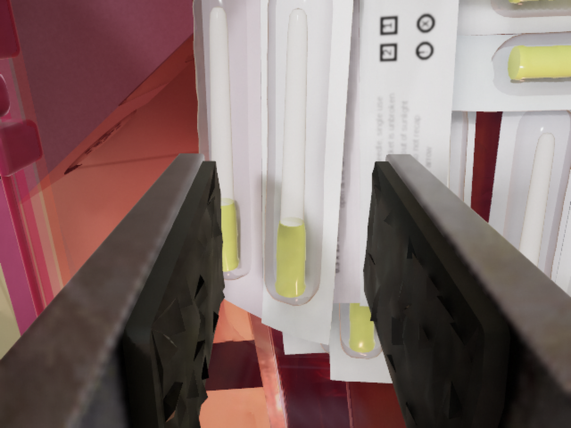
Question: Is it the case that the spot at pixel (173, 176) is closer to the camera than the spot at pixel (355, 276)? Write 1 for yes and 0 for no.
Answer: 1

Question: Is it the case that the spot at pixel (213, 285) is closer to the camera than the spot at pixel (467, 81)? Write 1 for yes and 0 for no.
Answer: 1

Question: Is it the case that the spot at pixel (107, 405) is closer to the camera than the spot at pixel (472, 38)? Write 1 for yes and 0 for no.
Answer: 1

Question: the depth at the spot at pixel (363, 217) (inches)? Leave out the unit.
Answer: 4.3

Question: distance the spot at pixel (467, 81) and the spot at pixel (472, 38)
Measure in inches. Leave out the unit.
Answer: 0.4

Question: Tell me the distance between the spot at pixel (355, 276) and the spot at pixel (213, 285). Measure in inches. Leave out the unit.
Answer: 2.2

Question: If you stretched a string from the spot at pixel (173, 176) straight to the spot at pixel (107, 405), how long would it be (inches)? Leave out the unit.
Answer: 1.5

